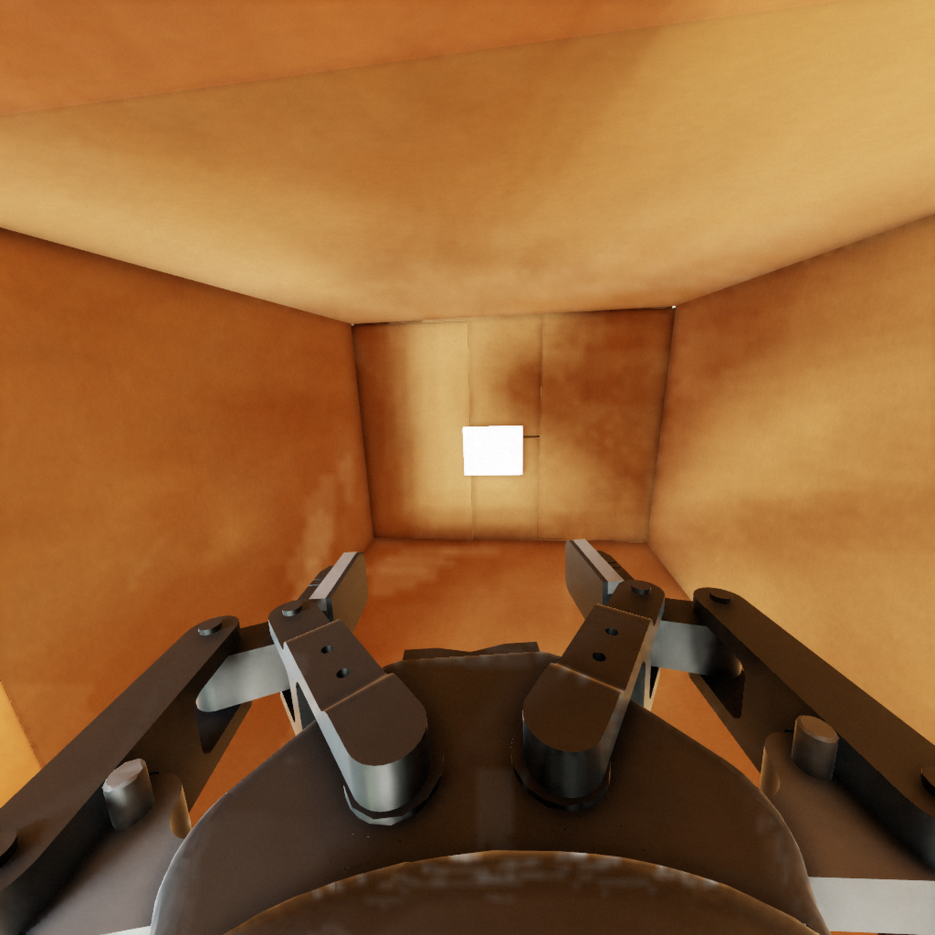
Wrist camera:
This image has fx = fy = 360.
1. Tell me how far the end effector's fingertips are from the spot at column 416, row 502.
That's about 0.298 m.
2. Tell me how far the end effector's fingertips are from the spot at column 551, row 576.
That's about 0.243 m.
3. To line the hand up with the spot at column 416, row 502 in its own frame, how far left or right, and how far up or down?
Move 0.054 m to the left and 0.056 m down.
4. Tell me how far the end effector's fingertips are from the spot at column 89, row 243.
That's about 0.194 m.
